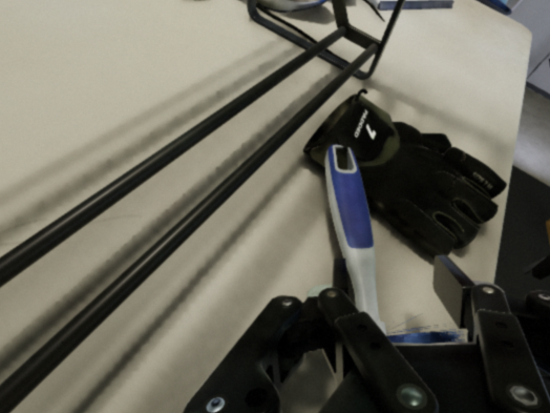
| the black wire rack seen at (12, 391) distance from viewpoint | 11.4cm |
| camera depth of point (248, 162) | 18.6cm |
| camera distance point (30, 408) minus point (432, 360) | 6.9cm |
| which nearer point (28, 243) vs the black glove seen at (447, 187) | point (28, 243) |
